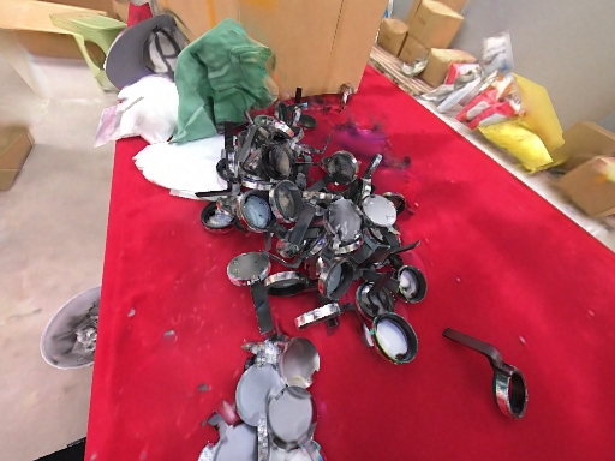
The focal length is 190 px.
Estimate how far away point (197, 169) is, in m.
0.405
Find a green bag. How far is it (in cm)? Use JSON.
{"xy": [208, 65], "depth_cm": 38.5}
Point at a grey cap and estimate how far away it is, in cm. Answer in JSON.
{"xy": [149, 57], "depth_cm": 59.1}
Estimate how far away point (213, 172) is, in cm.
41.3
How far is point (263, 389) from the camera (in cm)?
23.4
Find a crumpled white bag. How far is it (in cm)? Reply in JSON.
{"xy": [151, 112], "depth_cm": 45.1}
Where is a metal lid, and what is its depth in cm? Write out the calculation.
Location: (296, 353)
Edge pixels: (278, 362), (316, 352)
Apparent size = sqrt((316 - 278)**2 + (362 - 352)**2) = 39 px
Physical size ~ 5.7 cm
Distance = focal length * physical size / apparent size = 190 * 5.7 / 39 = 27.8 cm
